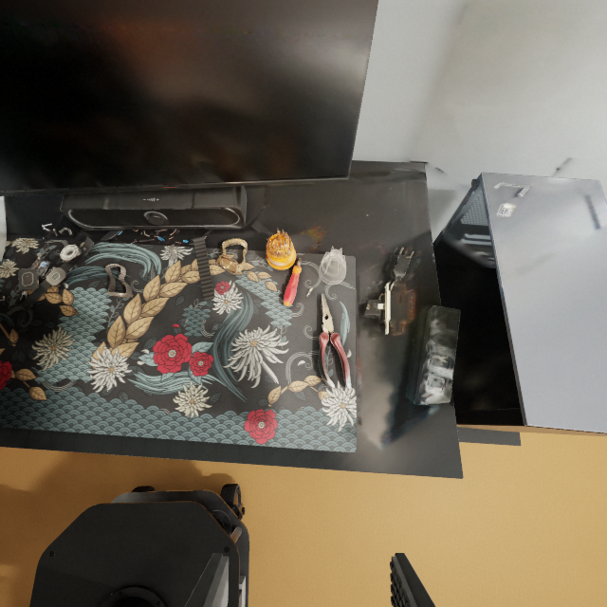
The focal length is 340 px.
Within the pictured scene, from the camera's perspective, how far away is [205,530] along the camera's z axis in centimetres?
81.3

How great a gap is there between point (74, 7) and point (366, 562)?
145.3cm

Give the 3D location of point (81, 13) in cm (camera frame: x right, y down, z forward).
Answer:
(-22.9, -29.9, 35.6)

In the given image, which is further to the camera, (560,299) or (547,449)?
(547,449)

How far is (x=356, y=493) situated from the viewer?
3.904 ft

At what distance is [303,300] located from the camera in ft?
2.07

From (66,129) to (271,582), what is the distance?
1.33 m

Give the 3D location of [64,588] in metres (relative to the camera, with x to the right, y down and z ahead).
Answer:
(-0.542, 0.645, 0.780)

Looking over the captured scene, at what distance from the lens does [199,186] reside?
0.61m

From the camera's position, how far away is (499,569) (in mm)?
1115

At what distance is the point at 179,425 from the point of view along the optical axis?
1.854ft

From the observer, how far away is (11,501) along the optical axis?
1196 mm

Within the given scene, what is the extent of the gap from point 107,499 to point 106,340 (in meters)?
0.91

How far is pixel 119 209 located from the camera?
620mm

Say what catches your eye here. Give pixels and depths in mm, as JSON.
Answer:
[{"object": "black soundbar speaker", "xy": [206, 207], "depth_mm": 615}, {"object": "dark grey square watch", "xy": [29, 274], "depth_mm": 642}, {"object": "red screwdriver handle", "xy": [286, 303], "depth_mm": 611}, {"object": "red handled pliers", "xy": [324, 338], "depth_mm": 585}]

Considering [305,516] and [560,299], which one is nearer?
[560,299]

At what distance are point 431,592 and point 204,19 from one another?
1513 mm

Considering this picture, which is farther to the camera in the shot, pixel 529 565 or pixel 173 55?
pixel 529 565
